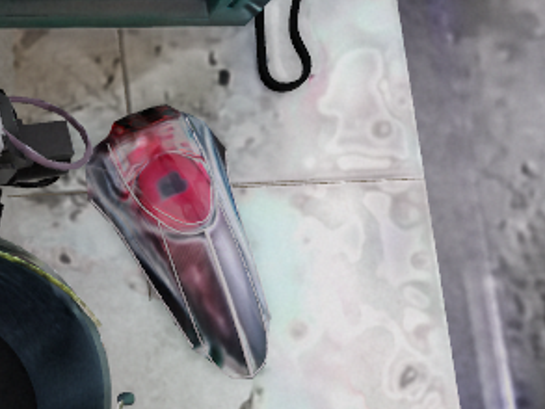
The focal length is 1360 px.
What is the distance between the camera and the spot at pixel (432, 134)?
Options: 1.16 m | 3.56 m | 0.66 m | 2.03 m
2.03 m
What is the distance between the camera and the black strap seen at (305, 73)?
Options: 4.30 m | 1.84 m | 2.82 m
1.84 m
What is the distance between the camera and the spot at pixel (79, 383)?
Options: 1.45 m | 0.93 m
1.45 m
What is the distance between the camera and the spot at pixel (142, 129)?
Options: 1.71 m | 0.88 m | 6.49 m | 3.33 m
1.71 m
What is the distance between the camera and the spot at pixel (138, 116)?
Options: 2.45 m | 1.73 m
1.73 m
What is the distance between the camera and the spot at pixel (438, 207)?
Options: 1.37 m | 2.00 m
2.00 m
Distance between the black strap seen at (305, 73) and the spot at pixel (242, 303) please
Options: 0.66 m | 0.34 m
0.34 m
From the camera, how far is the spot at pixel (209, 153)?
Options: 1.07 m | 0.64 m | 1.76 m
1.76 m
